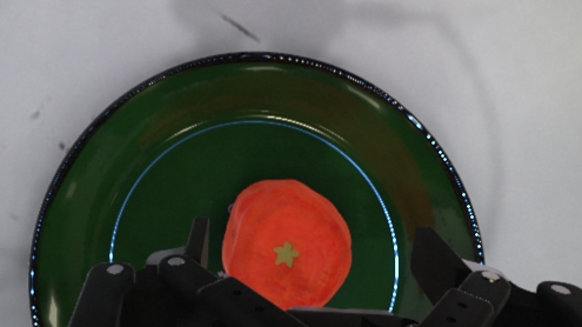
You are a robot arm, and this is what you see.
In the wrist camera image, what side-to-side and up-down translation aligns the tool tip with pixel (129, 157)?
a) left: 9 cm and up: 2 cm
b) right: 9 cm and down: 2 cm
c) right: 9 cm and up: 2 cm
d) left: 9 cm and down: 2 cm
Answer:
a) left: 9 cm and up: 2 cm
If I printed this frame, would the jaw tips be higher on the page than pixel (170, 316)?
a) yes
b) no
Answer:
a) yes
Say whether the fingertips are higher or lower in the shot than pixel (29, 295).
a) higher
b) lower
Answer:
a) higher
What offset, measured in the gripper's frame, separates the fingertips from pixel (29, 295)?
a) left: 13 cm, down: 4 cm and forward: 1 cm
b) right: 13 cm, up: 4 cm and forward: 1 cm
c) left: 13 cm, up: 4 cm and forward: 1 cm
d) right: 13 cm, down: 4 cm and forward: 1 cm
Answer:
a) left: 13 cm, down: 4 cm and forward: 1 cm
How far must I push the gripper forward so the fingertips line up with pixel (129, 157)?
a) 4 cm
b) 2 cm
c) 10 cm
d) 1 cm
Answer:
a) 4 cm
